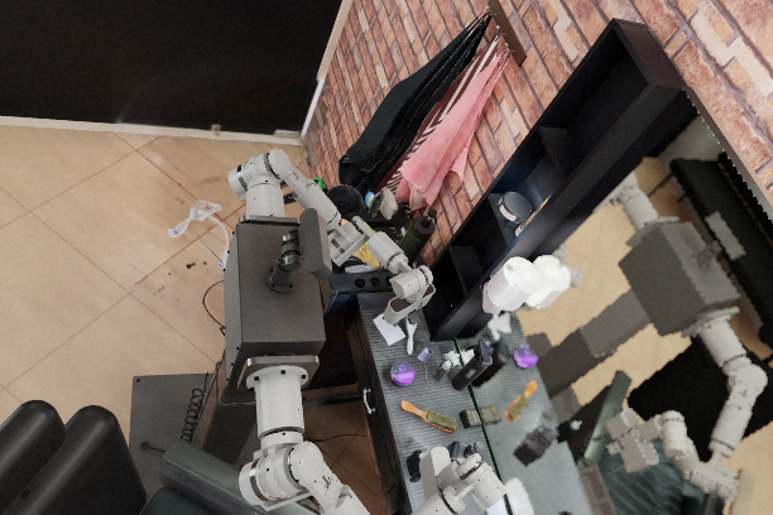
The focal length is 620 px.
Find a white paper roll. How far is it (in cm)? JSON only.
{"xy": [521, 274], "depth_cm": 169.5}
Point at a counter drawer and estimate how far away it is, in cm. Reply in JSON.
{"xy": [364, 379], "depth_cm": 201.9}
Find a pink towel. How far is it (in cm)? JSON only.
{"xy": [423, 188], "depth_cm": 211.1}
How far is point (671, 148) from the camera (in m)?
1.294
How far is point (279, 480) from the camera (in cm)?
120.4
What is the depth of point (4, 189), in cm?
274.5
